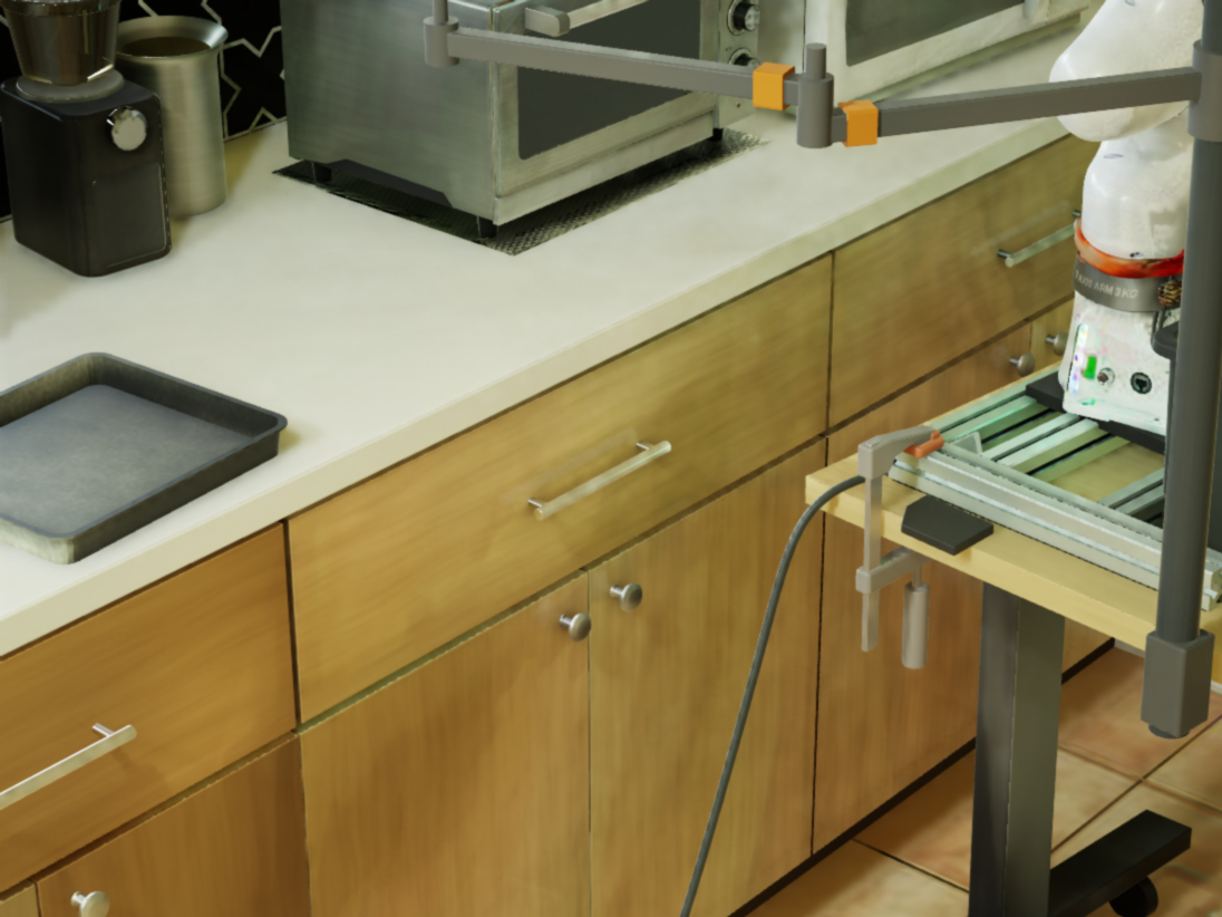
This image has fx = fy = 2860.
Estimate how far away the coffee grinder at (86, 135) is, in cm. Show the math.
Physical size: about 16.7 cm
Opposite edges: (3, 142), (162, 129)
Apparent size = sqrt((162 - 3)^2 + (142 - 129)^2) = 160 px
Depth = focal length * physical size / apparent size = 2860 * 16.7 / 160 = 298.5 cm
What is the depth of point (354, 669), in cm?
261.2
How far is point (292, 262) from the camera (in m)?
2.88
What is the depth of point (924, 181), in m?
3.12
